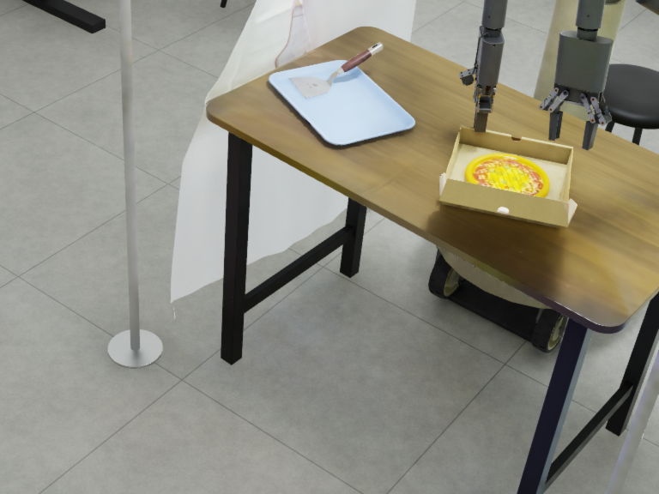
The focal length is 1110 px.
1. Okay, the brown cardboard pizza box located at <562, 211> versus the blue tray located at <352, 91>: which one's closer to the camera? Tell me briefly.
the brown cardboard pizza box
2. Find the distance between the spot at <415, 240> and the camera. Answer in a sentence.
Its depth is about 10.9 feet.
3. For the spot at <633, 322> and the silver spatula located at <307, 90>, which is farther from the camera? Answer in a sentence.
That's the spot at <633, 322>.
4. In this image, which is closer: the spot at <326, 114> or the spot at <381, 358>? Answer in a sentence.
The spot at <326, 114> is closest.
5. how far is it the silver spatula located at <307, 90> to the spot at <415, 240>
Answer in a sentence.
It's about 3.1 feet.
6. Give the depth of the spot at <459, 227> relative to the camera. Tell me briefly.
Roughly 7.1 feet.
